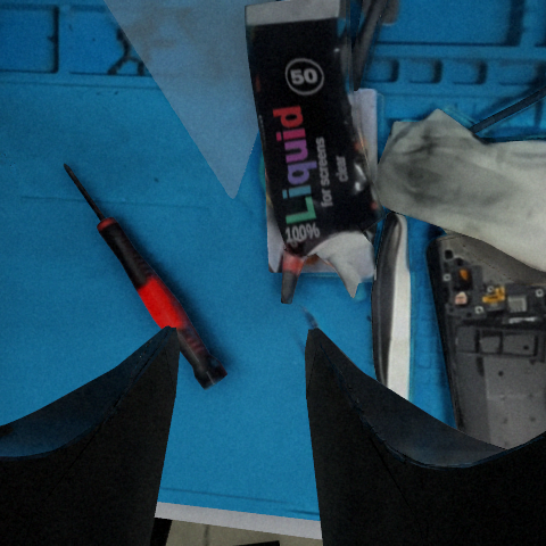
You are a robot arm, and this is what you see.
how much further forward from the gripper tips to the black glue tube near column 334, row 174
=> 5 inches.
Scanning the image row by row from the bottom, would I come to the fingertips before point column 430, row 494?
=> No.
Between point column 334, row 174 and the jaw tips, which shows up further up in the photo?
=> Point column 334, row 174.
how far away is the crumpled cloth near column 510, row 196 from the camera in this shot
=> 10 inches.
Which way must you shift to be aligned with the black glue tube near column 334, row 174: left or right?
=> Right.
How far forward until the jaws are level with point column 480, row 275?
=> 4 inches.
